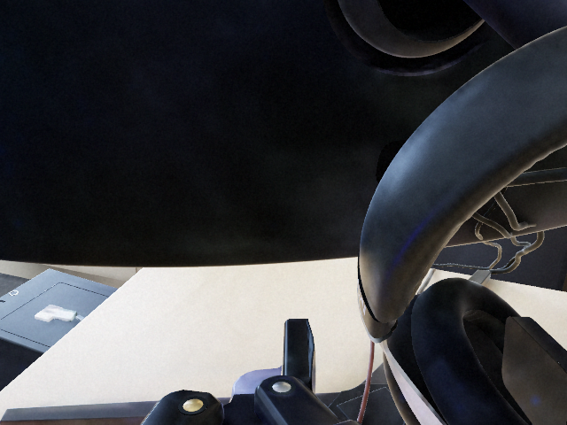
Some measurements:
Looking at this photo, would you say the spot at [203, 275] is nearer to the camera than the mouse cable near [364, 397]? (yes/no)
No.
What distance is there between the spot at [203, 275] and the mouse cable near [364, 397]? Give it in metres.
0.275
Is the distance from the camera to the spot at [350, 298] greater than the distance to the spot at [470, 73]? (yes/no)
Yes.
